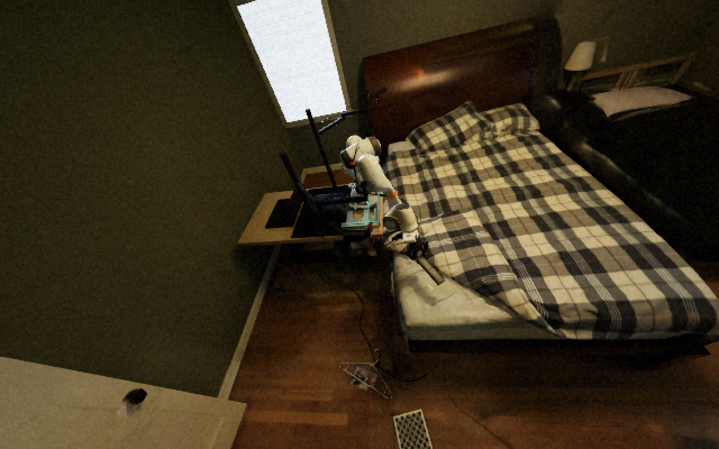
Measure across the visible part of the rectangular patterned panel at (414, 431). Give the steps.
Real size ≈ 18.9 cm
Endpoints: (397, 436), (426, 428)
Size in the image = √((426 - 397)² + (436 - 428)²) = 30 px
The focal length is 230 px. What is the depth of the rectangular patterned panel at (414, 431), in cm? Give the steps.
Depth = focal length · real size / size in the image = 230 · 18.9 / 30 = 144.9 cm
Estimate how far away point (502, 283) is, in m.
1.194
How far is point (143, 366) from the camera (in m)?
1.227
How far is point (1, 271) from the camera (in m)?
0.828
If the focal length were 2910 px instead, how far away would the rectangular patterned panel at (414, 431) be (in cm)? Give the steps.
Depth = focal length · real size / size in the image = 2910 · 18.9 / 30 = 1833.3 cm
